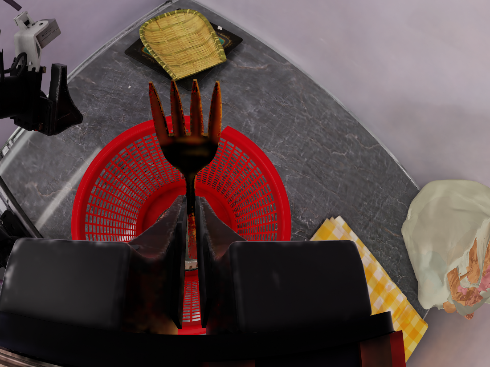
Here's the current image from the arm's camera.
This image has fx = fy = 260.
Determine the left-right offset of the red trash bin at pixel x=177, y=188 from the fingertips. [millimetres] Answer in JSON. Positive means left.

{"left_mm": 44}

